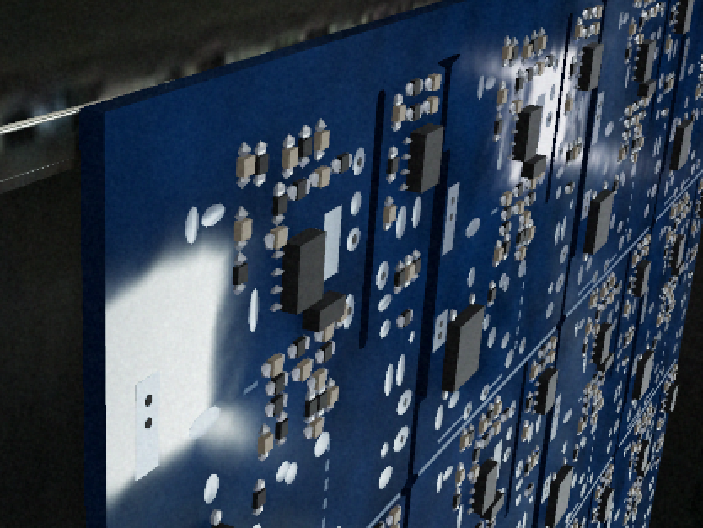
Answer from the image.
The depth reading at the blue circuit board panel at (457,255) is 12.2 cm.
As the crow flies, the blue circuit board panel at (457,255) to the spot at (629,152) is 6.7 cm.
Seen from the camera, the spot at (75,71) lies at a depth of 6.5 cm.
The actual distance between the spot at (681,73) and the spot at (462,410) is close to 9.2 cm.
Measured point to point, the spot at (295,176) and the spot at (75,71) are 2.4 cm apart.
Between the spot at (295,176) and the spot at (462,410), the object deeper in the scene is the spot at (462,410).
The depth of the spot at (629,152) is 18.1 cm.
